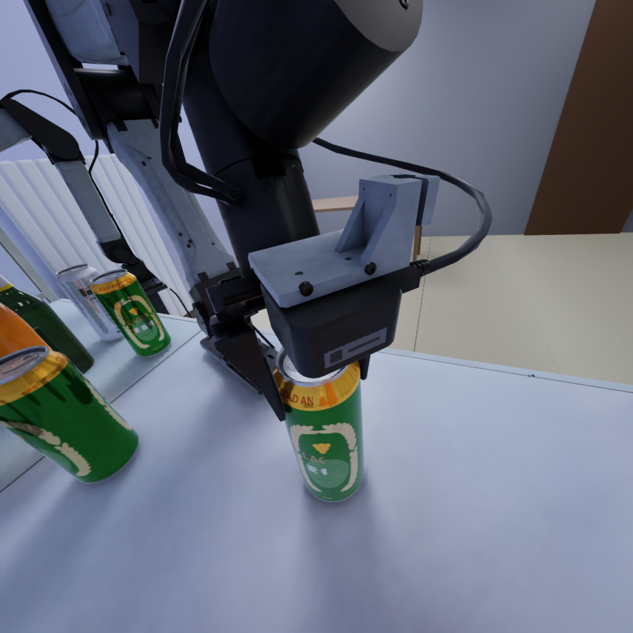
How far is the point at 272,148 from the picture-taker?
129mm

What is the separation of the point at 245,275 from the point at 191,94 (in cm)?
9.2

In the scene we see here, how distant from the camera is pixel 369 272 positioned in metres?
0.083

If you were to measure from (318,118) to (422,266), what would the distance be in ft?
0.246

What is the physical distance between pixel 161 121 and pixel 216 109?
0.192 feet

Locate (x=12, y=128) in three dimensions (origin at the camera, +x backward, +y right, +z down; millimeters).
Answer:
(-538, -660, -409)

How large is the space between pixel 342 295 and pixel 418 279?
1.55 inches

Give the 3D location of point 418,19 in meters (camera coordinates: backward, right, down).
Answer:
(-0.083, 0.034, -0.100)

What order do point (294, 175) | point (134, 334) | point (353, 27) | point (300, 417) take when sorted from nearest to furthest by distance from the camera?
point (353, 27) < point (294, 175) < point (300, 417) < point (134, 334)

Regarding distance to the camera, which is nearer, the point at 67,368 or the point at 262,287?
the point at 262,287

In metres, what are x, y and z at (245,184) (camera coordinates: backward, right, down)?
(-0.129, -0.037, -0.069)

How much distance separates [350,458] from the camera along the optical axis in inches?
8.08

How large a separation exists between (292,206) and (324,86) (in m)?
0.057

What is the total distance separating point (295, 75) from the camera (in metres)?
0.083

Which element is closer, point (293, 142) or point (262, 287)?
point (262, 287)

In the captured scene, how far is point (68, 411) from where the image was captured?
0.244 metres

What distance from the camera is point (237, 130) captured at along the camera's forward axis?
12.3cm

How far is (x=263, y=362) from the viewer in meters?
0.142

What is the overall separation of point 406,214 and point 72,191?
0.904 metres

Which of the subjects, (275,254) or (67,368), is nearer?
(275,254)

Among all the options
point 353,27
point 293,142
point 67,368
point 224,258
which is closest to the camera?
point 353,27

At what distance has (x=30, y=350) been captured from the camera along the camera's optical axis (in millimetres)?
251

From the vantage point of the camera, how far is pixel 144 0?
109 mm
